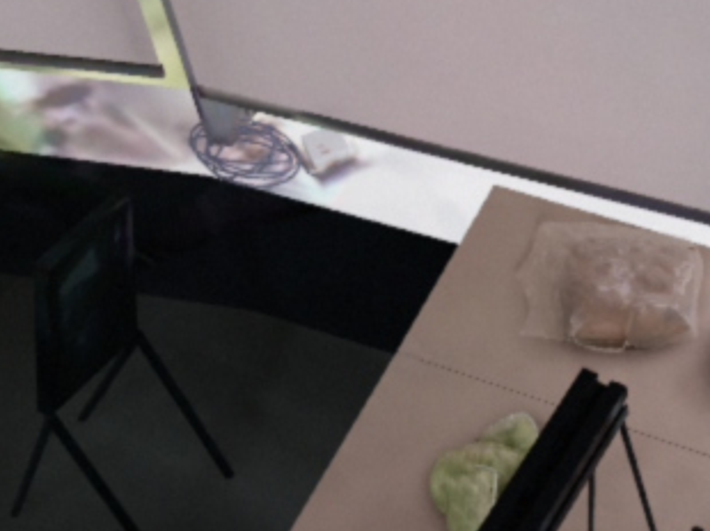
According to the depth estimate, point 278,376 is 11.6 ft from the camera.
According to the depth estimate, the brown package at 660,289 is 8.1 ft from the camera.
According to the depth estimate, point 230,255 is 11.5 ft from the camera.
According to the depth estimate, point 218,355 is 11.8 ft from the camera.
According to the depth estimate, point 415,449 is 8.0 ft from the camera.
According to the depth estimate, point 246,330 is 11.9 ft from the camera.
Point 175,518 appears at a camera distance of 10.9 ft.
